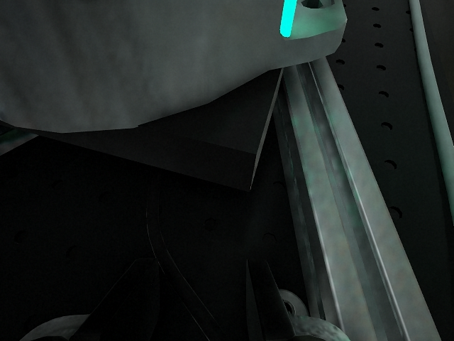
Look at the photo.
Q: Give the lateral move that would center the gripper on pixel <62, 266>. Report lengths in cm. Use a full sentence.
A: The lateral shift required before the jaws line up with pixel <62, 266> is 5.7cm to the left.
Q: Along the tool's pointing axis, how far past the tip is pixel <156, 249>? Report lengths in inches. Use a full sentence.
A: The fingertips would come level with pixel <156, 249> after a forward move of 0.3in.
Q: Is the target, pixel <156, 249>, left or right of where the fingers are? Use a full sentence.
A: The side of the gripper that pixel <156, 249> is on is the left.
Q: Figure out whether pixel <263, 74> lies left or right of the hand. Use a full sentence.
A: Relative to my fingers, pixel <263, 74> is on my right.
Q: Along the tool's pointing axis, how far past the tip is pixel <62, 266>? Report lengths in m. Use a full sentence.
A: To be level with pixel <62, 266>, the gripper must still advance 0.011m.
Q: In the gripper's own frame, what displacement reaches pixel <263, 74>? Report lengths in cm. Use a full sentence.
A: In the end effector's own frame, reaching pixel <263, 74> takes a move of 2.2cm to the right, 7.4cm up and 0.7cm forward.
